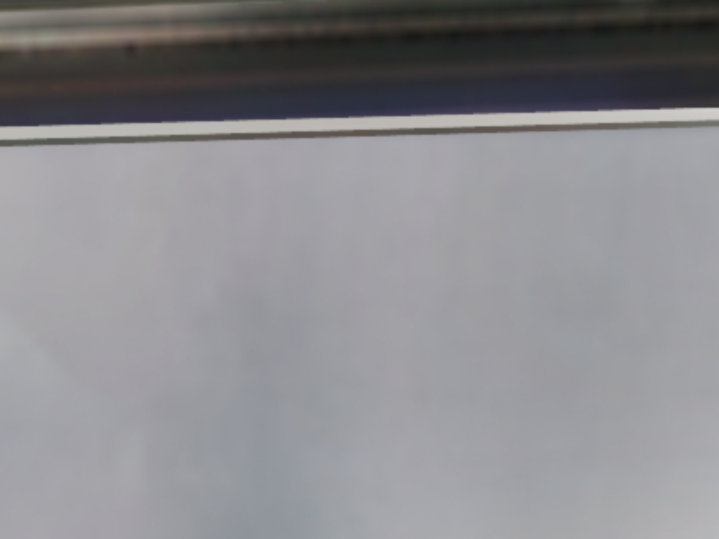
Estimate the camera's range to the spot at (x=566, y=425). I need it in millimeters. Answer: It's roughly 258 mm from the lens.
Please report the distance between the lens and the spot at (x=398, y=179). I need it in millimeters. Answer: Depth: 231 mm.
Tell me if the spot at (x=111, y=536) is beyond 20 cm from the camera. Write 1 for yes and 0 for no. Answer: 1
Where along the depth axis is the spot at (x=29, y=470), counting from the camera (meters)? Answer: 0.245 m from the camera.
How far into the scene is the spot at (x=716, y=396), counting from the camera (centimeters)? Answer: Roughly 26.0 cm.
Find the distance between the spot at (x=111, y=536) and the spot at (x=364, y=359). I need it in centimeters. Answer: Looks like 7.2 cm.
